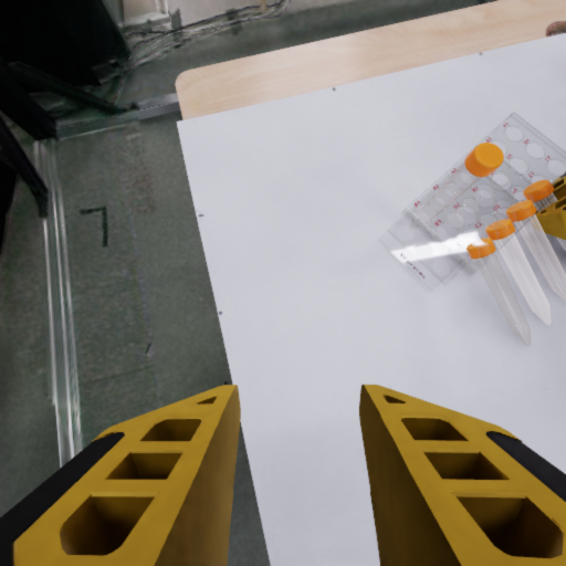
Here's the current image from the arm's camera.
Say which is nearer to the lens: the orange capped tube at pixel [541, 307] or pixel [163, 135]. the orange capped tube at pixel [541, 307]
Say whether pixel [378, 457] is located less than 10cm from the camera that shot this. Return a boolean. true
Does pixel [308, 388] appear deeper in the image than pixel [565, 506]? Return a boolean. true
I need to know which is nearer the camera, pixel [158, 164] or pixel [444, 125]. pixel [444, 125]
How much distance separates the camera from pixel [258, 412]? [cm] 27.4cm
What's the 3D distance the orange capped tube at pixel [541, 307] to pixel [444, 125]? [cm] 23.4cm
